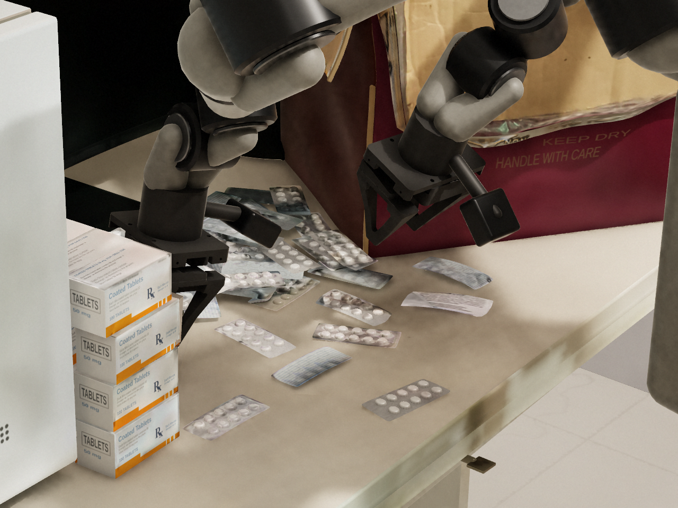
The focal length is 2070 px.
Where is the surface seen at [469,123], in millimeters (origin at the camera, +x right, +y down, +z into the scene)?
(115, -116, 1831)

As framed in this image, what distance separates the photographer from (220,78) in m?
1.48

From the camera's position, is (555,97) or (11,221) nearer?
(11,221)

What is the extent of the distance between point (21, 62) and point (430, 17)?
55.1cm

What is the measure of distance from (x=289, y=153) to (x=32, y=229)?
0.76m

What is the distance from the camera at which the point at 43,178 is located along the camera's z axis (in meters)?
1.57

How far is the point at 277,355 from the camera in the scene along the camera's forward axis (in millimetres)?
1910

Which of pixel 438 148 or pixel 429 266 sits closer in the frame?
pixel 438 148

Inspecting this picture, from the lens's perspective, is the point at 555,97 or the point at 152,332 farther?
the point at 555,97

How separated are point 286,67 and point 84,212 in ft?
2.57

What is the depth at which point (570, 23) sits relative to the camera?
2.00m

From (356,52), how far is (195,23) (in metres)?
0.56

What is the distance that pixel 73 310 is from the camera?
166.1cm

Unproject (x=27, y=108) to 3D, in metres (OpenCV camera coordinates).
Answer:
(-0.230, -0.108, 1.535)

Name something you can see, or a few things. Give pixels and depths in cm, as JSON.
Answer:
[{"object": "medicine carton", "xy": [108, 356], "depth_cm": 166.7}, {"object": "loose blister pack", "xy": [353, 308], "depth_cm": 199.7}]

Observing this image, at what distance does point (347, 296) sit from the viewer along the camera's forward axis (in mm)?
2014

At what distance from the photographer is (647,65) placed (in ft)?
4.79

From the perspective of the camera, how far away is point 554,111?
2020mm
